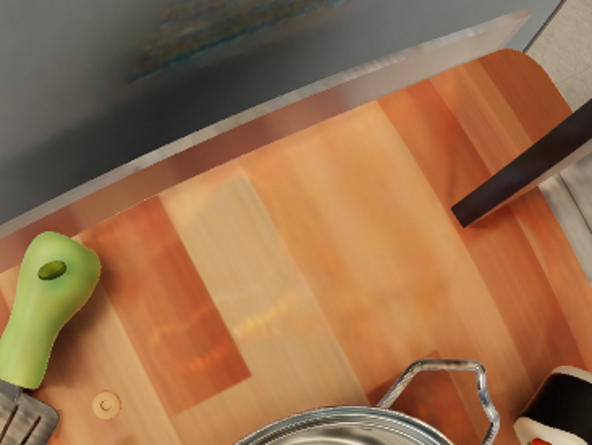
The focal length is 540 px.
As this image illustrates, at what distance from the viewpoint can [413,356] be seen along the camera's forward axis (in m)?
0.173

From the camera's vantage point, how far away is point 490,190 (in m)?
0.171

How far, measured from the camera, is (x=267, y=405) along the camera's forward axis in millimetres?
158

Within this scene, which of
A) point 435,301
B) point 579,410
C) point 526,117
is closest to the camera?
point 579,410

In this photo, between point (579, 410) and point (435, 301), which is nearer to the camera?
point (579, 410)

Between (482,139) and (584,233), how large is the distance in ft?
0.179

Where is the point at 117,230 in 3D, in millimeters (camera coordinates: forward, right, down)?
(163, -56, 2)

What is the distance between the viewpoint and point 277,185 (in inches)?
7.08

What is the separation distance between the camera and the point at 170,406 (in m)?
0.151

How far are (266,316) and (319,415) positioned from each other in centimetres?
4.2

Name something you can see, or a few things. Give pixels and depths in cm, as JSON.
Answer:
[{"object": "spatula", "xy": [36, 314], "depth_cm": 13.0}]

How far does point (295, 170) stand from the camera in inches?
7.20

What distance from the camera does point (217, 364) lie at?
158 mm

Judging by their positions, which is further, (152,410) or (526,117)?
(526,117)

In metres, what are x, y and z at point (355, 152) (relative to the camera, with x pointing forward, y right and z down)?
(0.190, 0.021, -0.025)

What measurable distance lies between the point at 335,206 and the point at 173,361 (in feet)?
0.243

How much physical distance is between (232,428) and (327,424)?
3.6 cm

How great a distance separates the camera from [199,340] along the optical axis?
0.159 m
